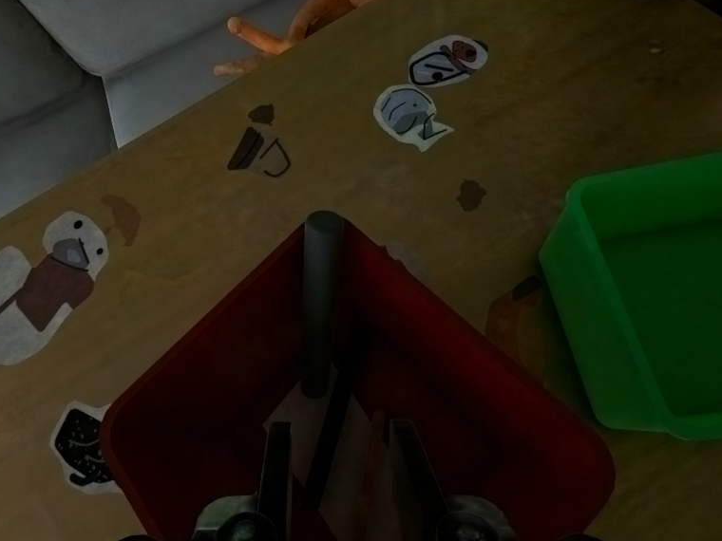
(1) left/right + up/down from the gripper axis to the dark rod @ (322,475)
[centimetres] Return JSON. Count right and up as positive.
Solution: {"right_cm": -0.2, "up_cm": -7.0}
(2) Quick one: fingertip distance to the thin reddish rod @ (359,531) (centimetres)? Return JSON.
Solution: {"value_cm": 11.6}
(3) how far the thick cylindrical rod @ (313,316) from gripper fingers
[centimetres] Return JSON.
Solution: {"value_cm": 7.7}
(4) Determine the lateral and vertical displacement of the end effector required to align it with the point at (579,94) in the end effector's frame. [centimetres] Return JSON. Use signs: + is right and up.
Solution: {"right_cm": 16.8, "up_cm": 12.6}
